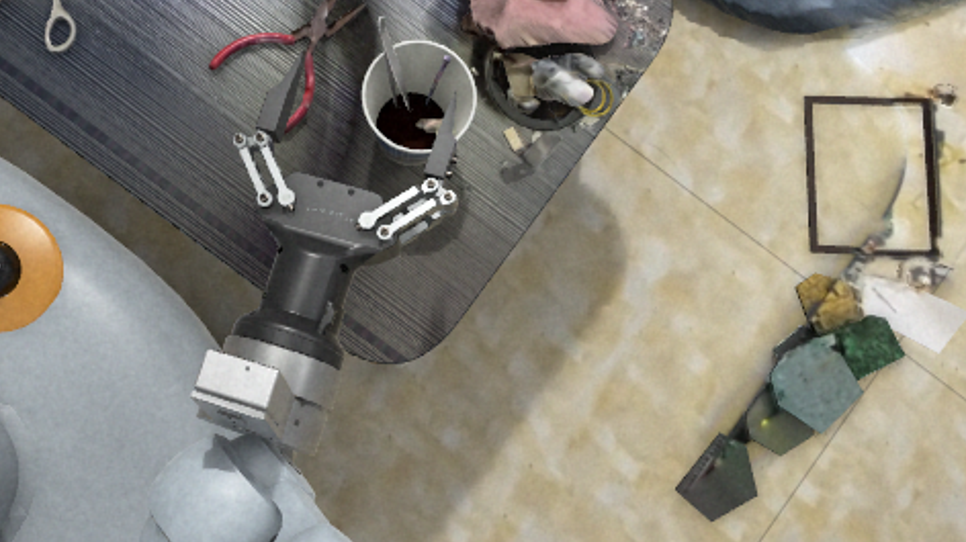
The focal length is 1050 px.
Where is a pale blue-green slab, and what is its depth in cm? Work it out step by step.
Position in the image: (809, 379)
Edge pixels: (793, 347), (832, 423)
Size in the image = √((832 - 793)² + (423 - 347)²) = 85 px
Physical size ≈ 8.7 cm
Depth = focal length × physical size / size in the image = 1050 × 8.7 / 85 = 107.5 cm
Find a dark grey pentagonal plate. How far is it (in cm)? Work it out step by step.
Position in the image: (711, 475)
Edge pixels: (700, 511), (747, 452)
Size in the image = √((747 - 700)² + (511 - 452)²) = 75 px
Physical size ≈ 7.8 cm
Depth = focal length × physical size / size in the image = 1050 × 7.8 / 75 = 109.2 cm
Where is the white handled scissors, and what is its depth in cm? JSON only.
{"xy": [58, 15], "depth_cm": 78.8}
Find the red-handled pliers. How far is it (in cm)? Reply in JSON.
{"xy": [320, 17], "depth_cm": 80.0}
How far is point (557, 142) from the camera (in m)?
0.812
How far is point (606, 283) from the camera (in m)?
1.078
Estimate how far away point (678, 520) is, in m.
1.071
